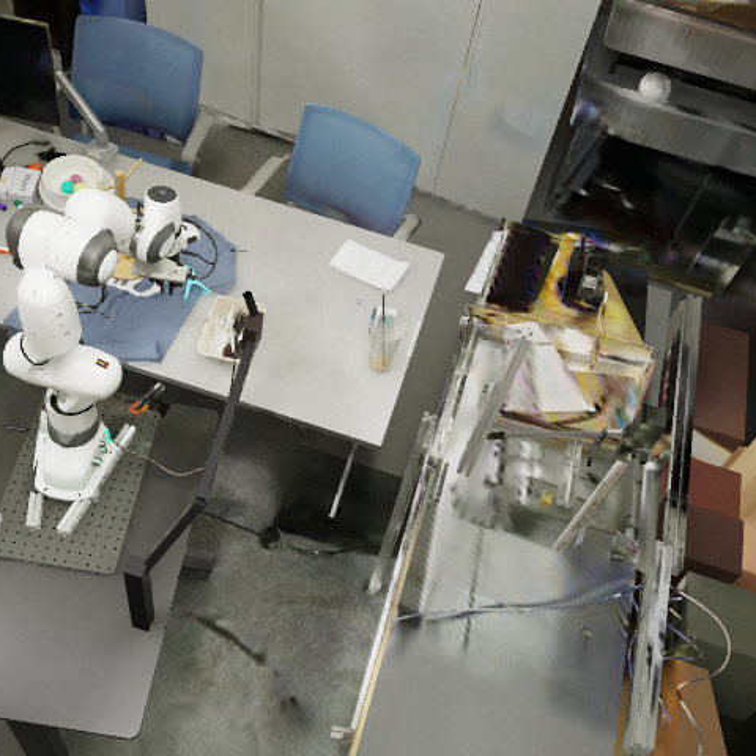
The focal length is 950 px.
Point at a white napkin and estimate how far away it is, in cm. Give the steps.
Location: (377, 266)
Edge pixels: (338, 251), (399, 279)
Size in pixels = √((399 - 338)² + (279 - 251)²) = 67 px
Real size ≈ 21.2 cm
Depth = focal length · real size / size in pixels = 950 · 21.2 / 67 = 300.6 cm
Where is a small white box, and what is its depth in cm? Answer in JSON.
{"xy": [29, 181], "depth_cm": 290.5}
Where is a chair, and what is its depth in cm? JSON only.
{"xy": [369, 169], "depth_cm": 315.8}
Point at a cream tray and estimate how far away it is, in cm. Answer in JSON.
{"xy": [226, 306], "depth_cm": 273.6}
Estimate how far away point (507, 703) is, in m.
2.214
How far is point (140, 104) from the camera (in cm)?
340.0
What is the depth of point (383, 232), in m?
3.205
